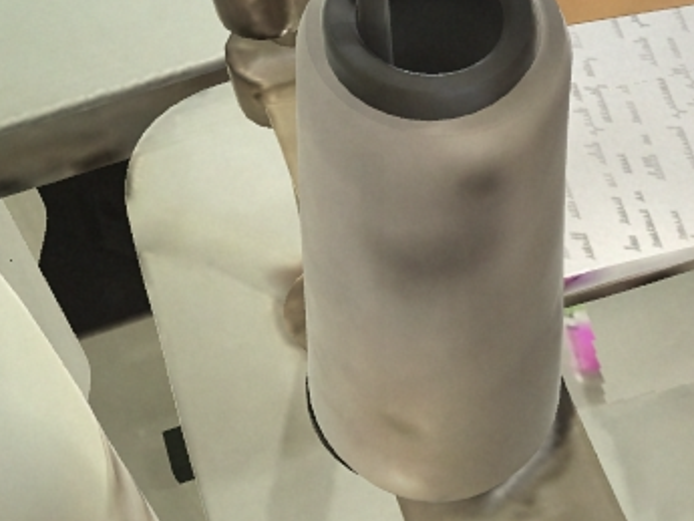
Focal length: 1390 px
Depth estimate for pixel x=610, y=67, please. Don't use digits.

four hundred seventy-three millimetres

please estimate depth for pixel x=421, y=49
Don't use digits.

two hundred seventeen millimetres

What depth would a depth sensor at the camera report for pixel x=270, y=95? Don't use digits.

three hundred thirty-six millimetres

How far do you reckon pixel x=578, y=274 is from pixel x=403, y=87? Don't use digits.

two hundred forty-nine millimetres

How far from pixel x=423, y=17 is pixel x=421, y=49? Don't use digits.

seven millimetres

